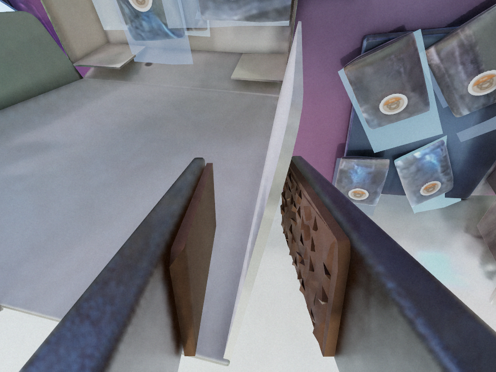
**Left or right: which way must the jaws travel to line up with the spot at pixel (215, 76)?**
left

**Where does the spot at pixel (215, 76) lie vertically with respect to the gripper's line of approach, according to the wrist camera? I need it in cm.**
up 5.0 cm

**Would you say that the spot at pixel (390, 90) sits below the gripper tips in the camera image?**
no

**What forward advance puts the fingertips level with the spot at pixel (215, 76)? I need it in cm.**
roughly 30.6 cm

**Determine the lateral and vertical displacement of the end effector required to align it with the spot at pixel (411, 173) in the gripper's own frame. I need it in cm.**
right 29.0 cm, then down 10.3 cm

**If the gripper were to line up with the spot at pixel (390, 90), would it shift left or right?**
right

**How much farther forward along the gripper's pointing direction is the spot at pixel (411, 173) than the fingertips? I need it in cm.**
roughly 31.8 cm

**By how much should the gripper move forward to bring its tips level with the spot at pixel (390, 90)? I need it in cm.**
roughly 27.6 cm

